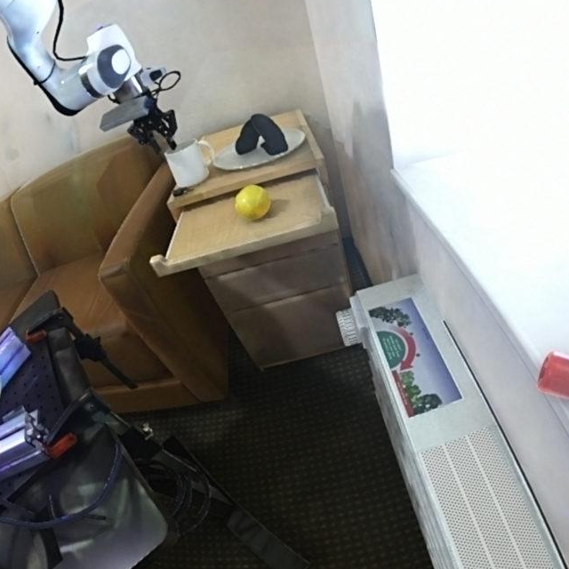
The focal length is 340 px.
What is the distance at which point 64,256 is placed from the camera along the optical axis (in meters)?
1.228

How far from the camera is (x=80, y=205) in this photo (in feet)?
3.738

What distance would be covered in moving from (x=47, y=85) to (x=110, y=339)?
65.4 centimetres

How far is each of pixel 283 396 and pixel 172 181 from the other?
82.0cm

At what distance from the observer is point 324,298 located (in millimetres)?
996

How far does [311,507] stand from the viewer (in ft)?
2.782

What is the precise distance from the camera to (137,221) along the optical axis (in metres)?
0.827

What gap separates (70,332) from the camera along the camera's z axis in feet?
1.696

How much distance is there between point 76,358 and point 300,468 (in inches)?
29.92

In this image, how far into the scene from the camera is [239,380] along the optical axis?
125.8 cm

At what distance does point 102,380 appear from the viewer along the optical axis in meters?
0.997

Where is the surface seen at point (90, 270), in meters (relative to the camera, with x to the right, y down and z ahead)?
(-0.727, -0.025, 1.118)

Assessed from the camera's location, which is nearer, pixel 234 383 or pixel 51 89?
pixel 51 89

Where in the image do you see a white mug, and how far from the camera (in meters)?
[190, 160], 0.766 meters

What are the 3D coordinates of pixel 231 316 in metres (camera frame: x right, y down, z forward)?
(-0.162, 0.100, 1.018)

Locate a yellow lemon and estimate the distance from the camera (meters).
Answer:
(250, 204), 0.630 meters

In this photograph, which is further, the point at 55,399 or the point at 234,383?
the point at 234,383

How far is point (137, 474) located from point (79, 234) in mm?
1171

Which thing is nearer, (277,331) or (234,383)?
(277,331)

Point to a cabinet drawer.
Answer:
(304,268)
